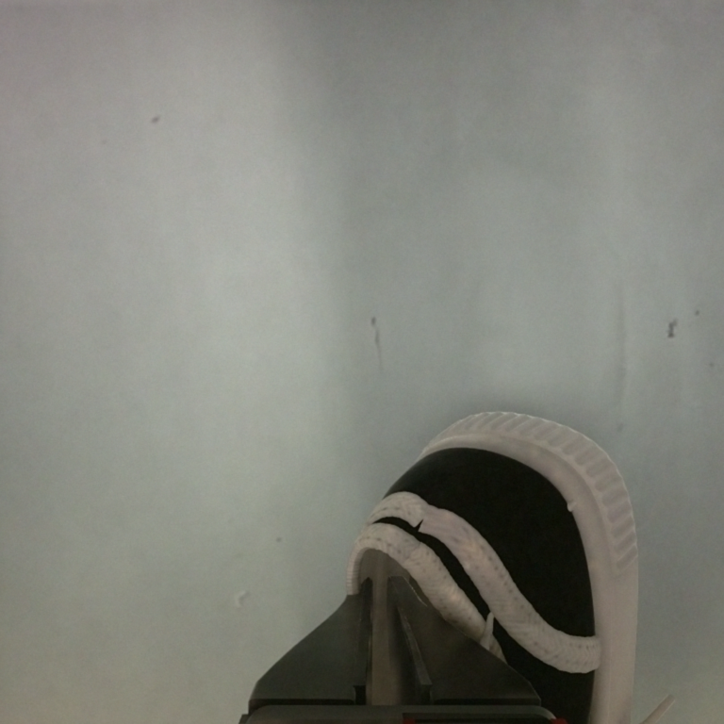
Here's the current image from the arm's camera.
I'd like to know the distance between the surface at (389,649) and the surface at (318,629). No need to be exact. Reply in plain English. I get 0.04 meters.
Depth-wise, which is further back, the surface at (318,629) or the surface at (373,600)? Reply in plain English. The surface at (373,600) sits farther back.
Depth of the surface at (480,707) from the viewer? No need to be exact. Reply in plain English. 0.10 meters or so.
